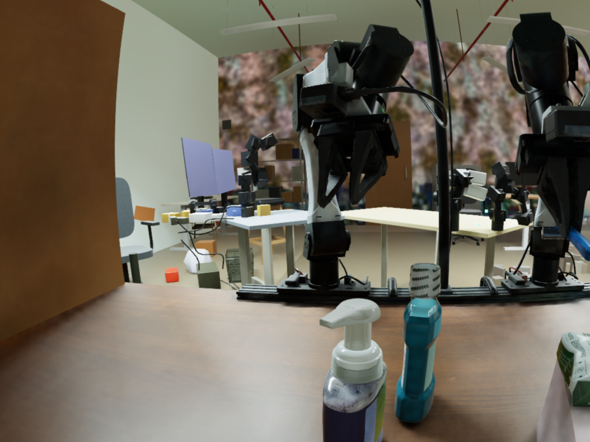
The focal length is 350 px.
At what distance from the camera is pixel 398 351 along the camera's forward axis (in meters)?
0.497

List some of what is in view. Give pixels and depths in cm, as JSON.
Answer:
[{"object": "blue disposable razor", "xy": [588, 251], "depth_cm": 21.5}, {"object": "pump bottle", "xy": [360, 424], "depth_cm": 24.1}, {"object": "thin black cable", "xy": [452, 160], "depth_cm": 68.1}, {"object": "teal mouthwash bottle", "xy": [422, 336], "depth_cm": 30.9}]

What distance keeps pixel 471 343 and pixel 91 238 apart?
0.859 m

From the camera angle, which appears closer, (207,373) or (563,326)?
(207,373)

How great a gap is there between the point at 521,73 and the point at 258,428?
1.591ft

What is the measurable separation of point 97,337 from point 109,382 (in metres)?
0.178

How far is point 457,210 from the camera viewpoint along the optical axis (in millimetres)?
1589

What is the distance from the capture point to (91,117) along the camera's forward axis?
0.759 metres

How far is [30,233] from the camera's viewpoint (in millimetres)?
596

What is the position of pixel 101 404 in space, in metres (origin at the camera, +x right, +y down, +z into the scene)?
(-0.250, 0.233, 0.362)

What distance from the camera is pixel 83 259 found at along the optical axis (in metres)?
0.753

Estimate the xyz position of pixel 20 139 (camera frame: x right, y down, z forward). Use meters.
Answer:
(-0.561, -0.171, 0.556)

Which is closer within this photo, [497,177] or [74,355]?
[74,355]

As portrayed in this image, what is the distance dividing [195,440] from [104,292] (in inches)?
25.37

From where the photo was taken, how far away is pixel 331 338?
0.560 metres

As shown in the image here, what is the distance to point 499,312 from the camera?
23.49 inches

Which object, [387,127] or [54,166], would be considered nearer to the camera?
[387,127]

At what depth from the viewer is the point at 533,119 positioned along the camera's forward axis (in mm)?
316
